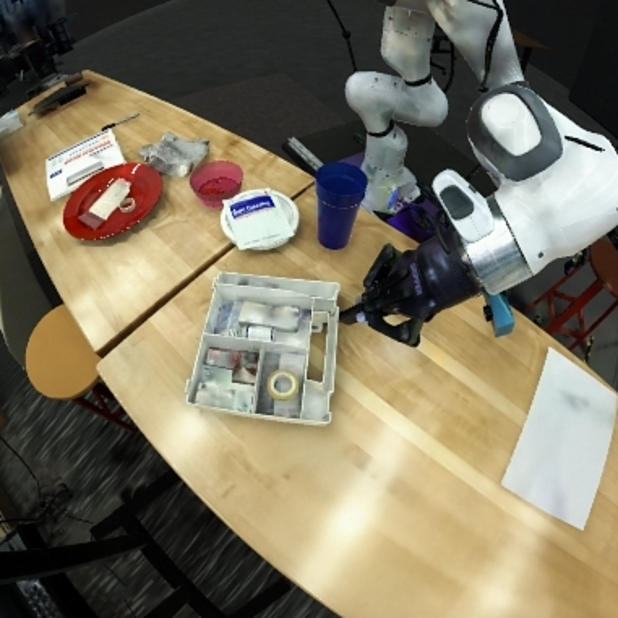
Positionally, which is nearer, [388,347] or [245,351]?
[245,351]

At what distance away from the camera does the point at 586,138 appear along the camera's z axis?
207 mm

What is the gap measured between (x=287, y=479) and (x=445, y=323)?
36.4 cm

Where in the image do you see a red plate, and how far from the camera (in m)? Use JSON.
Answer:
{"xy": [81, 200], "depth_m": 0.672}

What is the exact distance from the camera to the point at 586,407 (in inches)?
19.59

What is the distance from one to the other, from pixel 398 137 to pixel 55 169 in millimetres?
934

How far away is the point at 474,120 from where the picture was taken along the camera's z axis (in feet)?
0.882

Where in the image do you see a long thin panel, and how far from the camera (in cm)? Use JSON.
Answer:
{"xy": [12, 304], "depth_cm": 108.3}

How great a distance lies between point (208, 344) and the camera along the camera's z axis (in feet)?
1.734

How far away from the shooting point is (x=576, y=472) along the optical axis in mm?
442

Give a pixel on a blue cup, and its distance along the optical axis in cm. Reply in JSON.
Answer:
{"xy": [331, 223], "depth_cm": 57.6}

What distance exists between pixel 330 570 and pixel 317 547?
40 millimetres

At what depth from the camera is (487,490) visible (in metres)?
0.442

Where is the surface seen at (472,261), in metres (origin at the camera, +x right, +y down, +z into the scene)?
(0.146, -0.038, 0.283)

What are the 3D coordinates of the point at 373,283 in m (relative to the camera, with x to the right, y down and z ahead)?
(0.076, -0.029, 0.399)

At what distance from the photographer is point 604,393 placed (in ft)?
1.669

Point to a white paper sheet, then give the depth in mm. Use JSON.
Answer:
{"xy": [552, 476], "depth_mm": 443}

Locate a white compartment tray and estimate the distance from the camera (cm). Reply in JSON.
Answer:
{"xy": [242, 292], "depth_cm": 55.2}

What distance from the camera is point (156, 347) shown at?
0.531 m

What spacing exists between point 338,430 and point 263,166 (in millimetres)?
603

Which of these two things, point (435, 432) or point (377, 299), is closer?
point (377, 299)

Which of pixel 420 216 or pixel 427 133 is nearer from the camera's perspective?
pixel 420 216

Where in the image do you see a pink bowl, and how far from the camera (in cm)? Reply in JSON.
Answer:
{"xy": [234, 172], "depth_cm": 70.8}
